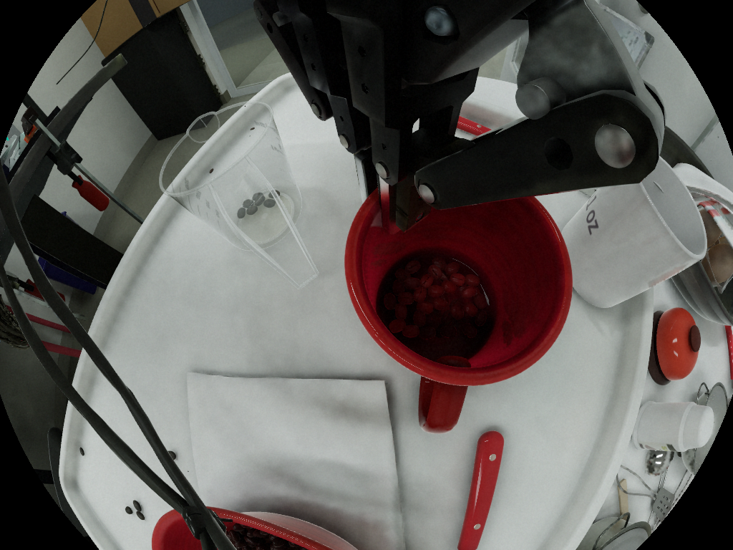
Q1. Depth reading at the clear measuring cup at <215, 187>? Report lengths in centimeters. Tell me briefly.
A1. Looks like 11.4 cm.

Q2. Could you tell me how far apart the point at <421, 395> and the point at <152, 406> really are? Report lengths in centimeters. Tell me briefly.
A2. Roughly 21.4 cm in a straight line.

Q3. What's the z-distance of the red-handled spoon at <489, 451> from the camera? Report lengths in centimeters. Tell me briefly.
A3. 11.8 cm or so.

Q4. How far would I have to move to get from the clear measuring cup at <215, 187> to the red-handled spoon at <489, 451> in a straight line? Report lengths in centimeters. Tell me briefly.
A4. Roughly 20.7 cm in a straight line.

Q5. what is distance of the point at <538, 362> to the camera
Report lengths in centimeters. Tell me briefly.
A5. 14.3 cm.

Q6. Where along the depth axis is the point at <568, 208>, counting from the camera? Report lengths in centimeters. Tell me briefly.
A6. Looks like 18.2 cm.

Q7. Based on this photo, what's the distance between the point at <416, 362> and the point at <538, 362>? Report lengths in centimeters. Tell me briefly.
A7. Roughly 12.1 cm.

